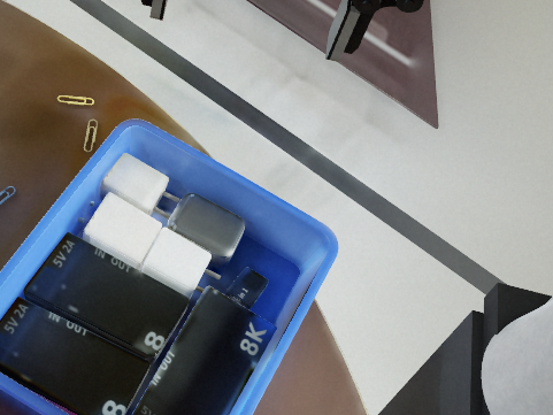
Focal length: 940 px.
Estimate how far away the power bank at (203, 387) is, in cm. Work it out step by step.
Physical size ≈ 6.1 cm
Opposite edges: (161, 363), (234, 405)
Apparent size = √((234 − 161)² + (405 − 363)²) = 84 px
Depth = focal length × physical size ÷ apparent size = 940 × 6.1 ÷ 84 = 68.3 cm
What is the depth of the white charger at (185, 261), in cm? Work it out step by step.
Physical size ≈ 4.1 cm
Opposite edges: (171, 287), (196, 244)
Apparent size = √((196 − 171)² + (287 − 244)²) = 50 px
Depth = focal length × physical size ÷ apparent size = 940 × 4.1 ÷ 50 = 77.1 cm
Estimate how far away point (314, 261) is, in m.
0.76
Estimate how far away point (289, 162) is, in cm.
177.2
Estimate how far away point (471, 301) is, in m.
1.66
